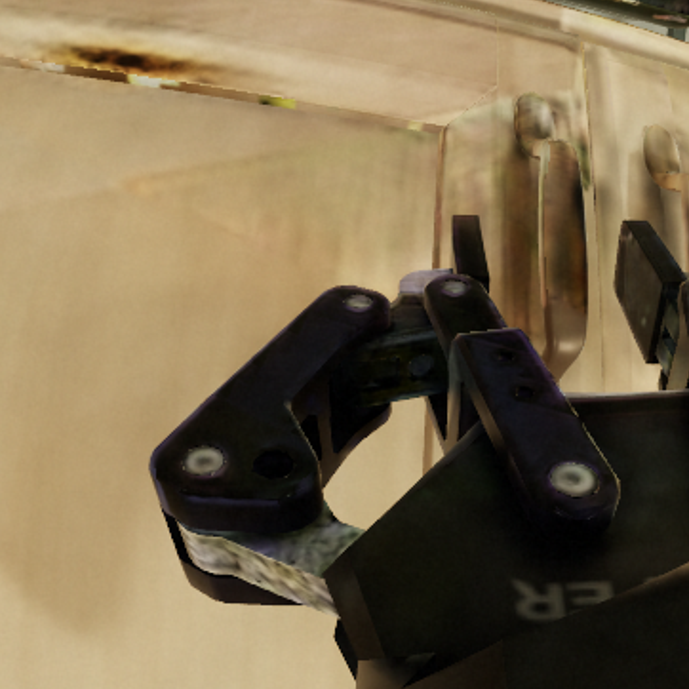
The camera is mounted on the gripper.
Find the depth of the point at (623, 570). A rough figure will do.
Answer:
3 inches.
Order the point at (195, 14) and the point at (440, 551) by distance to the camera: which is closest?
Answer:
The point at (440, 551).
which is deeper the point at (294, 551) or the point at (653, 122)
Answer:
The point at (653, 122).
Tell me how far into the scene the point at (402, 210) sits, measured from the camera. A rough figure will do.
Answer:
8 inches.
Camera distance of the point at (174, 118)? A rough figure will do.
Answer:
8 inches.
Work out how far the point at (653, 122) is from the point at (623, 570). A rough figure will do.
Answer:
8 inches.
